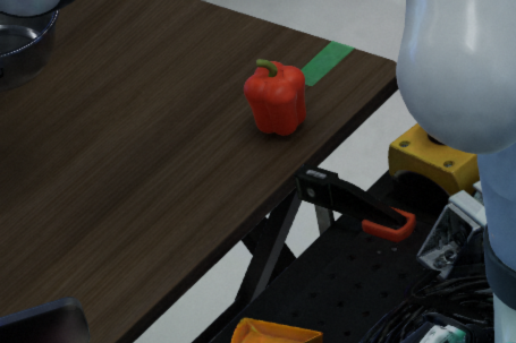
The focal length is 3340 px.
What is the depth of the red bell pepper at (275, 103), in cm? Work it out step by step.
Actual size ≈ 6.0 cm
Edge pixels: (275, 61), (275, 132)
Apparent size = 132 − 61 = 71 px
Distance from the camera = focal length × actual size ÷ apparent size = 3340 × 6.0 ÷ 71 = 282.3 cm
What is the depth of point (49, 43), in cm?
271.2
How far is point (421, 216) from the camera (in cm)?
270.2
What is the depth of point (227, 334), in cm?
262.3
